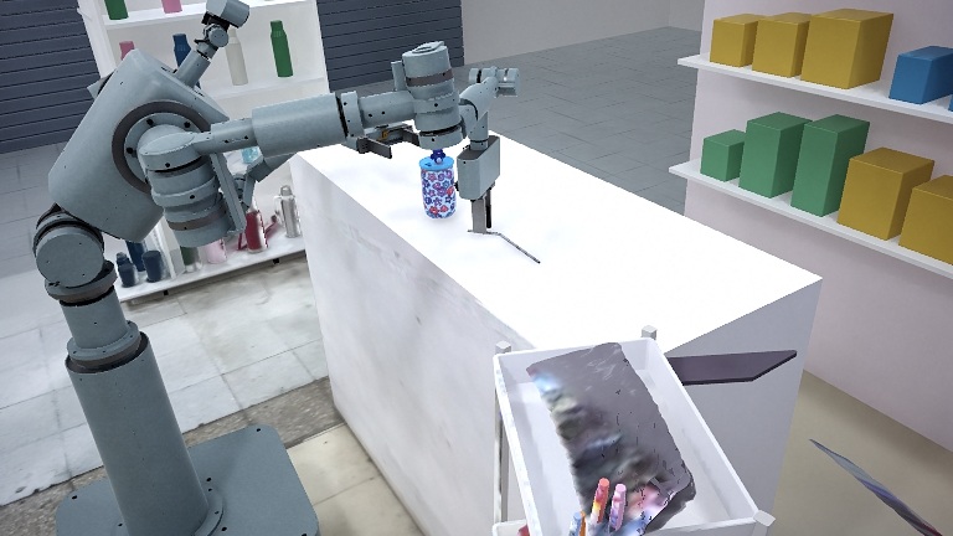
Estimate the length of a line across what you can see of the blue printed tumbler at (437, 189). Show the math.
Real size ~ 11.2 cm
Endpoints: (437, 170), (439, 218)
Apparent size = sqrt((439 - 437)**2 + (218 - 170)**2) = 48 px
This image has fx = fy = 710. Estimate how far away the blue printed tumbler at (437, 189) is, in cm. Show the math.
Depth = focal length * real size / apparent size = 710 * 11.2 / 48 = 165.7 cm
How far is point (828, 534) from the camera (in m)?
2.00
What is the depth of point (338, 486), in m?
2.26
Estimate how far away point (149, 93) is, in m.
1.19
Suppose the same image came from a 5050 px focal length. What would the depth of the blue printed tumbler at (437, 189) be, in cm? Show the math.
Depth = focal length * real size / apparent size = 5050 * 11.2 / 48 = 1178.3 cm
